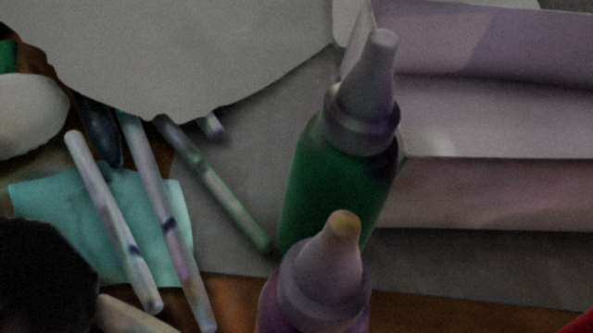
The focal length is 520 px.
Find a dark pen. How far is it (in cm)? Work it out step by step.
Location: (90, 117)
Edges: (85, 131), (113, 119)
Size in the image = √((113 - 85)² + (131 - 119)²) = 30 px
Real size ≈ 1.4 cm
Depth = focal length × real size / size in the image = 520 × 1.4 / 30 = 24.3 cm
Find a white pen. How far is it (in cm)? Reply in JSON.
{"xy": [136, 143], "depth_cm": 23.6}
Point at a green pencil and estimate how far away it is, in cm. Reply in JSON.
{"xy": [241, 210], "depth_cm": 22.1}
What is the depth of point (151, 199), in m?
0.22
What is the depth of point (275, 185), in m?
0.24
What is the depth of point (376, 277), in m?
0.22
